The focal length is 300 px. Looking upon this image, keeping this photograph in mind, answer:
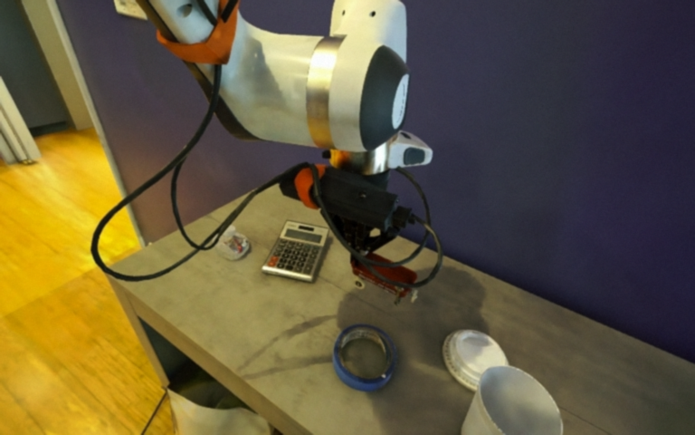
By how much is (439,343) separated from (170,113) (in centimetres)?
101.7

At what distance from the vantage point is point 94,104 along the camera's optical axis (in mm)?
1175

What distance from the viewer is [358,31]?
252 mm

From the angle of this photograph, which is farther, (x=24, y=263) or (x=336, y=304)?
(x=24, y=263)

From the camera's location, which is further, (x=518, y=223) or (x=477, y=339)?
(x=518, y=223)

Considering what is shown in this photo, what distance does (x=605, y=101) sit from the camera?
450 millimetres

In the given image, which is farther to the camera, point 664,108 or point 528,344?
point 528,344

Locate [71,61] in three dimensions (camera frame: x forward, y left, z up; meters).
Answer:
(1.097, 1.002, 0.568)

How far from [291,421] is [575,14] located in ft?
2.237

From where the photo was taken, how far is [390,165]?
0.373m

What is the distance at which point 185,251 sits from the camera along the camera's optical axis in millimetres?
613

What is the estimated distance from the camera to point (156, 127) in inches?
41.15

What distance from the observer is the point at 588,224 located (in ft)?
1.763

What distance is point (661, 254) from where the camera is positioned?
506 millimetres

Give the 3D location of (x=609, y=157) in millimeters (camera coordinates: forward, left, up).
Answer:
(478, -416, 95)

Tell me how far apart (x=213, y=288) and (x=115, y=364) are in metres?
0.966

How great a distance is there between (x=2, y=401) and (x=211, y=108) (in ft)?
4.823
